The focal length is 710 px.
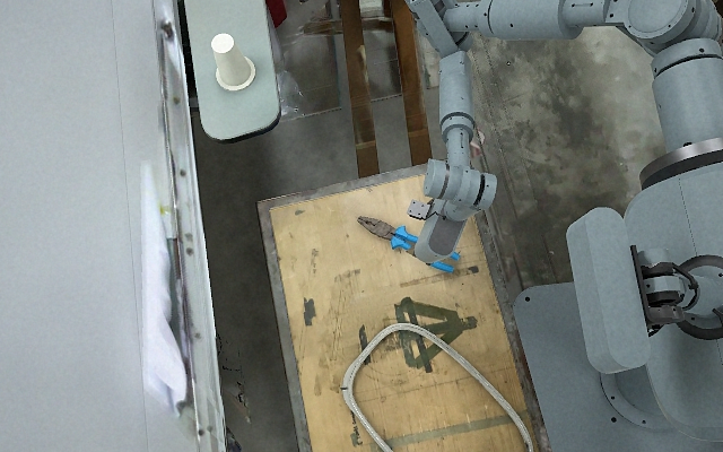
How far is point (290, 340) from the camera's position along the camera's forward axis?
53.16 inches

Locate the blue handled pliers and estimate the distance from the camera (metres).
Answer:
[386,229], 1.393 metres

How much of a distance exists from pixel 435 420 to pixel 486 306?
23.3 cm

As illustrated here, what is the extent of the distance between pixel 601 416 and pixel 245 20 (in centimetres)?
123.6

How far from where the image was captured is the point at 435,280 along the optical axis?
53.89 inches

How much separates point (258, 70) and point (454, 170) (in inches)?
26.76

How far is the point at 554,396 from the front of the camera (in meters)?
1.72

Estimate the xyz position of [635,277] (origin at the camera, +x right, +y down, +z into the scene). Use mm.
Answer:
(260, 49, 672)

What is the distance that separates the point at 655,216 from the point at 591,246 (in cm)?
19.5

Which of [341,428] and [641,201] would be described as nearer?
[641,201]

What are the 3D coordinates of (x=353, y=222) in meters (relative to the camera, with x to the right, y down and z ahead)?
(-0.017, -0.008, 1.416)

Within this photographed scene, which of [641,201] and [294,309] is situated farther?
[294,309]

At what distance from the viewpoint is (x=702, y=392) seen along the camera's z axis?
753mm

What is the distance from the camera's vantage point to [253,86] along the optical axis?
1.49 m

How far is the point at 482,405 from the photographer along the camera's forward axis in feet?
4.24

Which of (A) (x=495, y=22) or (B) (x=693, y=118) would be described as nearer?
(B) (x=693, y=118)

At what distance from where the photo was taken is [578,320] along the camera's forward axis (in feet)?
5.81

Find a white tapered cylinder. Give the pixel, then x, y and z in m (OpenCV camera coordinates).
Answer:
(229,75), at (-0.269, -0.308, 1.447)

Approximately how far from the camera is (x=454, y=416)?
50.75 inches
